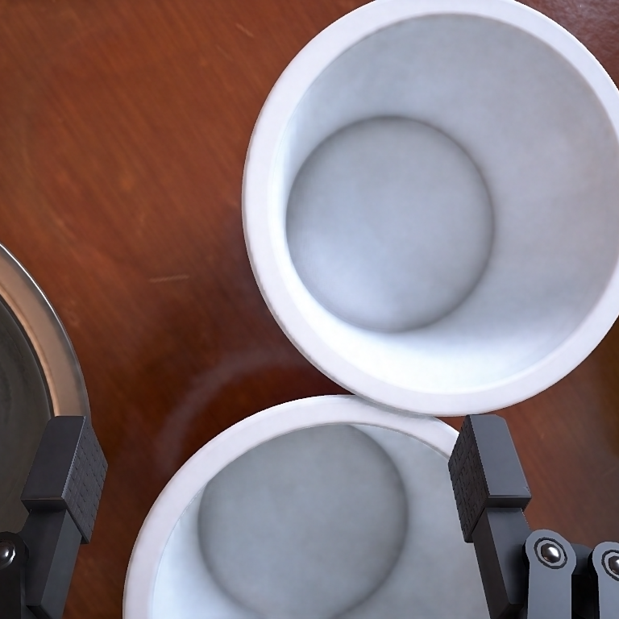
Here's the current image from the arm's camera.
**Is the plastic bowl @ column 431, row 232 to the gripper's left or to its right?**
Right.

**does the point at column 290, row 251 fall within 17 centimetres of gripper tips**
Yep.

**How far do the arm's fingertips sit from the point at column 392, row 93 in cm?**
12.8 centimetres.

